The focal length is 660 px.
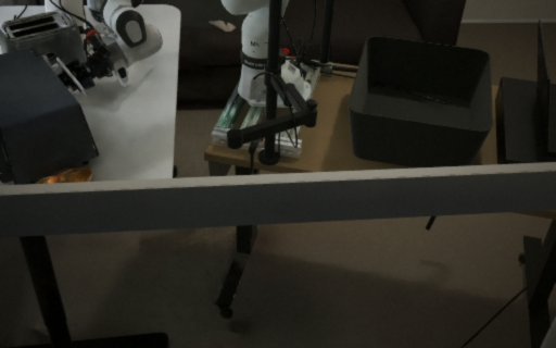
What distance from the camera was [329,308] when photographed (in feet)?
7.825

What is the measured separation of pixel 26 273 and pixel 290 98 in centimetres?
145.2

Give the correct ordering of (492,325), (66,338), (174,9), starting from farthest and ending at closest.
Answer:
(174,9), (492,325), (66,338)

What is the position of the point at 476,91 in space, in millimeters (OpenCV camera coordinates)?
(615, -255, 2044)

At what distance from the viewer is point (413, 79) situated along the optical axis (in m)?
2.118

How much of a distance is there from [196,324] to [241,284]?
24.1cm

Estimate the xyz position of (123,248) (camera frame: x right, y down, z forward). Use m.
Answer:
(-0.606, 0.291, 2.576)

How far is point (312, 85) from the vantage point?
2084 millimetres

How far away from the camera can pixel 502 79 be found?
2.040m

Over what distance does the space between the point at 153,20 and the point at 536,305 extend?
170.4 cm

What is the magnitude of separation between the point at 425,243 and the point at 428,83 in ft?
2.598

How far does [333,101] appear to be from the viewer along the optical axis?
2.084 metres

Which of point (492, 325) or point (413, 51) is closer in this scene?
point (413, 51)

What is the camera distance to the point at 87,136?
1.735 meters

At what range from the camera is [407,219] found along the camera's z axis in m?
2.754

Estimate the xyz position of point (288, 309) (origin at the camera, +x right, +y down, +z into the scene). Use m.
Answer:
(0.037, 0.488, 2.375)

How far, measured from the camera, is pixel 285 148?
72.44 inches

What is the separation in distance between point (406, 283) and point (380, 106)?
77.3 centimetres

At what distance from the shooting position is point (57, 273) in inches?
97.19

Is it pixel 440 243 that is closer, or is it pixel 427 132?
pixel 427 132

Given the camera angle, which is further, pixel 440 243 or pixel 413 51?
pixel 440 243

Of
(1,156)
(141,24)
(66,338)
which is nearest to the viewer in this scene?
(1,156)

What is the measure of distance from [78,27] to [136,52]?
243mm
